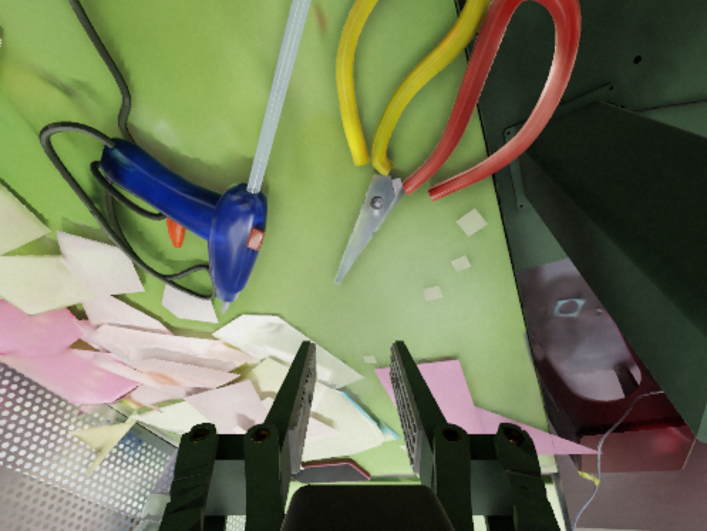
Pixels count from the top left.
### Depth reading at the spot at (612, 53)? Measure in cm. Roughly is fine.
55

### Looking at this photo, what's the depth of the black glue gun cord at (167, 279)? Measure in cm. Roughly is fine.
26

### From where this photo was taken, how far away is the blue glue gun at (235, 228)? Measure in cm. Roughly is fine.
21

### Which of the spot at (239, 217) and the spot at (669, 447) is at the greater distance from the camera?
spot at (669, 447)

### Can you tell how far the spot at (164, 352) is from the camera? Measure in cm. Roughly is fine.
33

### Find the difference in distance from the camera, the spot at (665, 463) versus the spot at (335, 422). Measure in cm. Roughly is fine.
60

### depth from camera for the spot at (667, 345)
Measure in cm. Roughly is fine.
26

